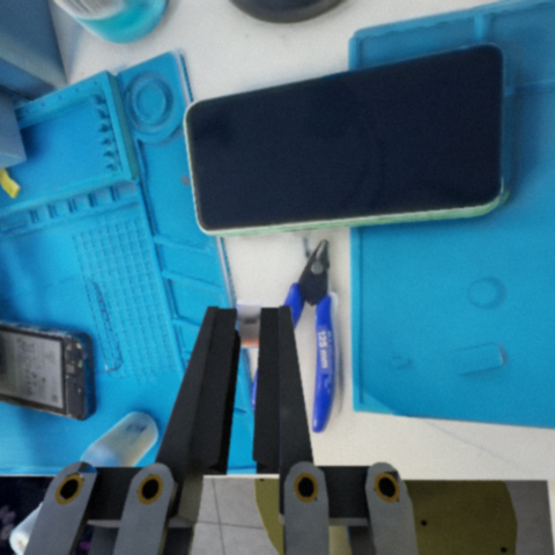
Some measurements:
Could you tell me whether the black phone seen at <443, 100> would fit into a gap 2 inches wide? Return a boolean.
false
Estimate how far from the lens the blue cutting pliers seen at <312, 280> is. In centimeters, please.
Approximately 17.7 centimeters.
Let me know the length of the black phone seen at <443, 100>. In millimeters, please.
Roughly 163 millimeters.
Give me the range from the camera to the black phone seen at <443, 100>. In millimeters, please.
Close to 136 millimeters.
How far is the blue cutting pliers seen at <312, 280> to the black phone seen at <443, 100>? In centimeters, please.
Close to 11.3 centimeters.
